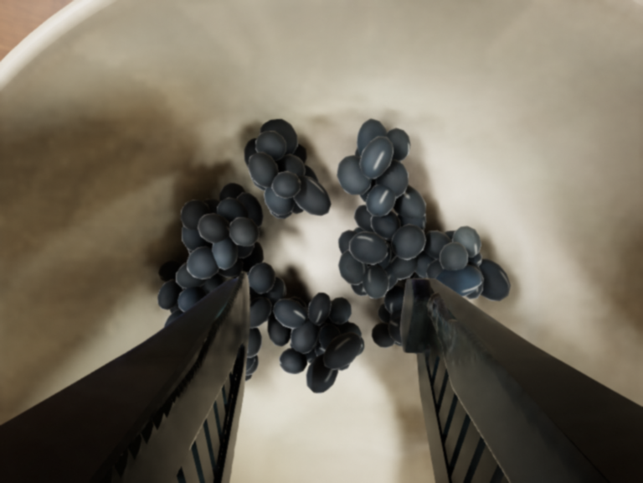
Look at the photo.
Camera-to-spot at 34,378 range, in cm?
roughly 9.7 centimetres
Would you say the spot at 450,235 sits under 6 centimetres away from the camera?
nope
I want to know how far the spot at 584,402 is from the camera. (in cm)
roughly 3.9 centimetres
